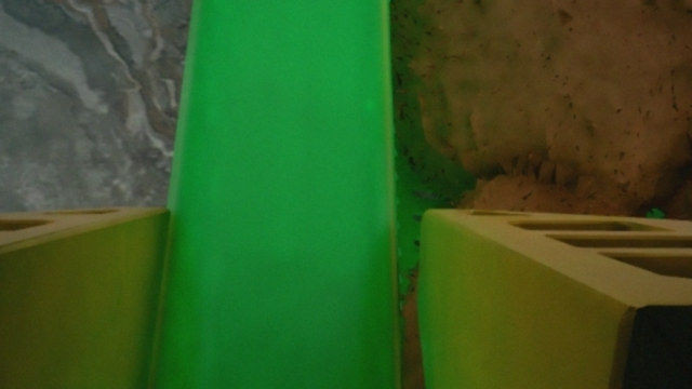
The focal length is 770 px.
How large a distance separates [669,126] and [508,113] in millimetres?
30

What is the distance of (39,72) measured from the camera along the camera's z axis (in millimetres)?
215

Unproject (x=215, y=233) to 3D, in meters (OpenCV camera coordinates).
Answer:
(-0.013, 0.004, 0.077)

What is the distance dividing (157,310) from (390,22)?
122 millimetres

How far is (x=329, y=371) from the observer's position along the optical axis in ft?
0.239

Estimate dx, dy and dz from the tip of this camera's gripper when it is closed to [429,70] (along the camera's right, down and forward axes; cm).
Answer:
(2.3, -3.5, 7.4)

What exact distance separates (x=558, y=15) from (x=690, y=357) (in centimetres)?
13.0

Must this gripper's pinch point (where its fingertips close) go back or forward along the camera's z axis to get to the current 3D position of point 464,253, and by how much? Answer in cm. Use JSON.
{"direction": "back", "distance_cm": 3.1}

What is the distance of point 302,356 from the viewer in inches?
2.87

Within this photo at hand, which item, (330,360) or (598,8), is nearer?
(330,360)

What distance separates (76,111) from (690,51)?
0.511 feet

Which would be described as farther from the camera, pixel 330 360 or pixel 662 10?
pixel 662 10

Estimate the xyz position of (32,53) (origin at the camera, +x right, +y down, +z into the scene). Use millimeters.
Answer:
(-89, -40, 217)

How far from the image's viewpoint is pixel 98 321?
0.061 m

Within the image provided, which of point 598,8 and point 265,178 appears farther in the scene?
point 598,8

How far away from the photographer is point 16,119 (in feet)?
0.680

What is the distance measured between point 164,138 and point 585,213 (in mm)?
120

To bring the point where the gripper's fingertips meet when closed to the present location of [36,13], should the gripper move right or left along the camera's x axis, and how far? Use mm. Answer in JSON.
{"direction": "left", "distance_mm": 85}

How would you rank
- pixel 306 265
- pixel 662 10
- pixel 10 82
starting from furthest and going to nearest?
pixel 10 82, pixel 662 10, pixel 306 265

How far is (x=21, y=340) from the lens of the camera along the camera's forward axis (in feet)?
0.156

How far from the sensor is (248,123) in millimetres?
84

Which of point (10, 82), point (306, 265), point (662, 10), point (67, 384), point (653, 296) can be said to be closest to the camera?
point (653, 296)

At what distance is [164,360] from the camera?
0.072 meters

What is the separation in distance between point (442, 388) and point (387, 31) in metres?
0.051

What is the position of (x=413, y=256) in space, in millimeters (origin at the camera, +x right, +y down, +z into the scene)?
(17, 16, 195)

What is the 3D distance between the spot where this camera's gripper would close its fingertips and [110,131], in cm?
13.9

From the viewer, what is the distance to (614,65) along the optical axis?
142 millimetres
